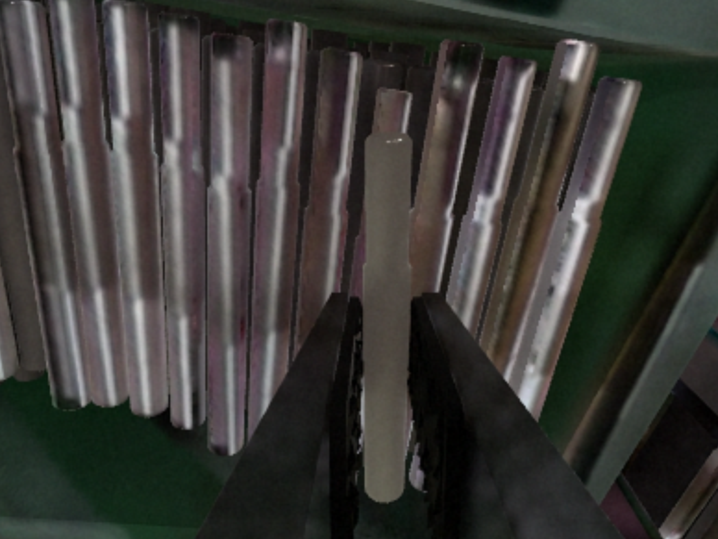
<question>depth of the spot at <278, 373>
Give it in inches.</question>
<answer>6.2 inches or so.</answer>
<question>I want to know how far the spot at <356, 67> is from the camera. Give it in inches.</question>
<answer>4.8 inches from the camera.</answer>
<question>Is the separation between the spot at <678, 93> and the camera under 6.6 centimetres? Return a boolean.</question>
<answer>False</answer>
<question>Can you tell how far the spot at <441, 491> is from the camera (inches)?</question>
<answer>Approximately 2.3 inches.</answer>
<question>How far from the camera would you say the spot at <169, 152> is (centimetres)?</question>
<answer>13.9 centimetres or so.</answer>
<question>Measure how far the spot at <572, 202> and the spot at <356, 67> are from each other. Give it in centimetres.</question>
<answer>About 6.7 centimetres apart.</answer>
